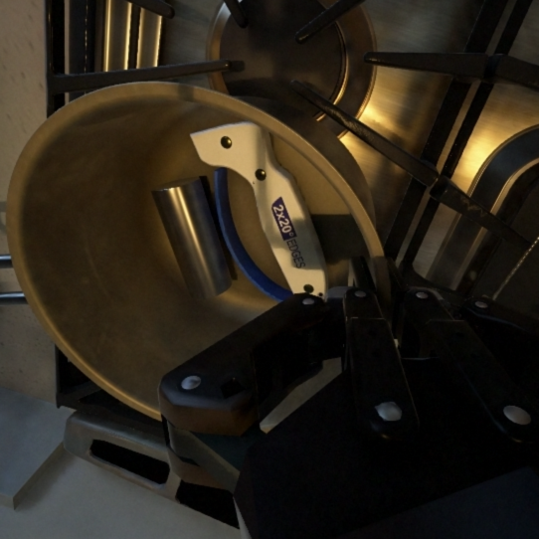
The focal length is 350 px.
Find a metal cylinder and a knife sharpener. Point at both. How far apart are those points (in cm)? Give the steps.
Metal cylinder: at (181, 221), depth ≈ 22.0 cm
Knife sharpener: at (297, 238), depth ≈ 23.1 cm
Offset in the image plane ≈ 7.3 cm
Depth offset = 23.1 − 22.0 = 1.1 cm
Distance = √(offset in the image plane² + depth offset²) = √(7.3² + 1.1²) = 7.4 cm
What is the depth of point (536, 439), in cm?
6.5
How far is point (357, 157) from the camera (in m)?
0.309
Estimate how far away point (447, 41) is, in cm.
26.8
